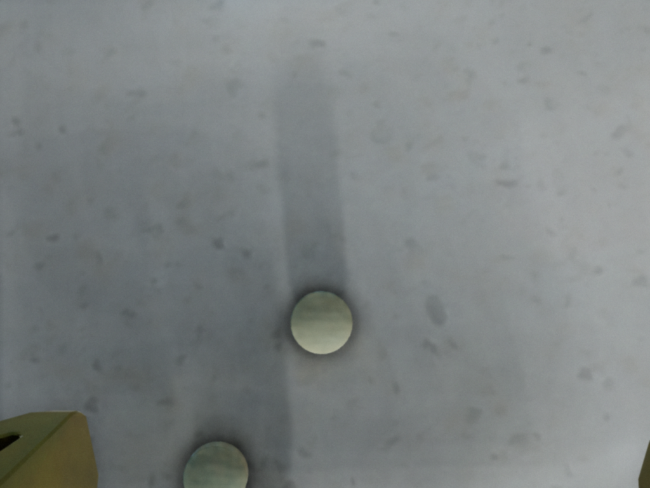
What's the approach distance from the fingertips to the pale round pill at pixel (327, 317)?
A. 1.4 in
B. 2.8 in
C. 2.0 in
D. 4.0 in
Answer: A
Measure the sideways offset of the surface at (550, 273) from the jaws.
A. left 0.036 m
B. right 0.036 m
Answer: B
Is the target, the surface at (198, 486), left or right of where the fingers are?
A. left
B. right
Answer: A
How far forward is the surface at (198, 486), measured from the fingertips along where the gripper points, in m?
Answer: 0.020 m
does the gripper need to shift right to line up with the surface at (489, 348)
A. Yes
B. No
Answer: A
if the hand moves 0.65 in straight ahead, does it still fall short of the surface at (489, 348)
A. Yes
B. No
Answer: A
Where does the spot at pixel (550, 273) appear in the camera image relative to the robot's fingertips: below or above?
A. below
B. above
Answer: B
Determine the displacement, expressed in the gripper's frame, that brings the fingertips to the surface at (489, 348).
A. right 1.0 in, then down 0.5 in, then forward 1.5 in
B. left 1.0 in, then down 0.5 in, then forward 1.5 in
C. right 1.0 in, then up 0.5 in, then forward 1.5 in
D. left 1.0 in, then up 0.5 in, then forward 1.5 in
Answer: A
